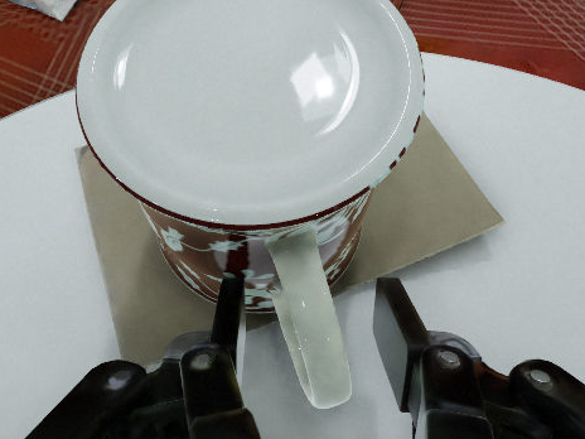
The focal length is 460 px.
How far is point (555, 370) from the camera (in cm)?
10.6
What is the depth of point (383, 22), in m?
0.129
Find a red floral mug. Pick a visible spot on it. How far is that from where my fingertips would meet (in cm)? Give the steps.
Where the fingertips would meet: at (308, 300), depth ~ 15.8 cm
Red floral mug: at (278, 170), depth ~ 11.1 cm
Ahead = object depth - fingertip depth = 11.1 - 15.8 = -4.7 cm
Right of the fingertips ~ -1.1 cm
Down from the fingertips ~ -4.0 cm
Total distance = sqrt(ahead**2 + right**2 + down**2) = sqrt((-4.7)**2 + (-1.1)**2 + (-4.0)**2) = 6.3 cm
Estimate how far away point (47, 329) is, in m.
0.187
